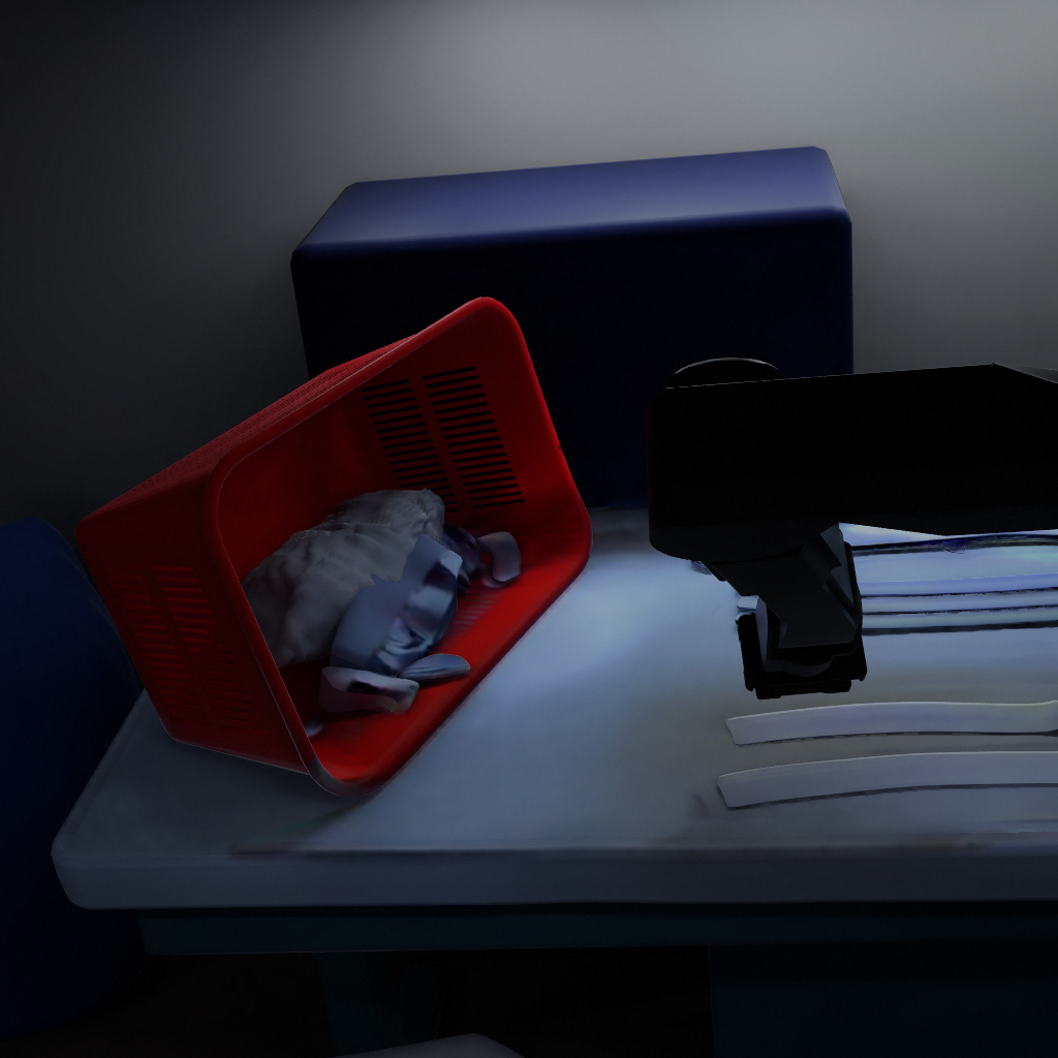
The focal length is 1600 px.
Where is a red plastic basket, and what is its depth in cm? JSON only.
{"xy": [204, 505], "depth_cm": 136.0}
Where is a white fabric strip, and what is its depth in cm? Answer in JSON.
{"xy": [883, 721], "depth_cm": 150.3}
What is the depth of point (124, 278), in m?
2.386
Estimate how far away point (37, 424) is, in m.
2.503
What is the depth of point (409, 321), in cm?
194.8
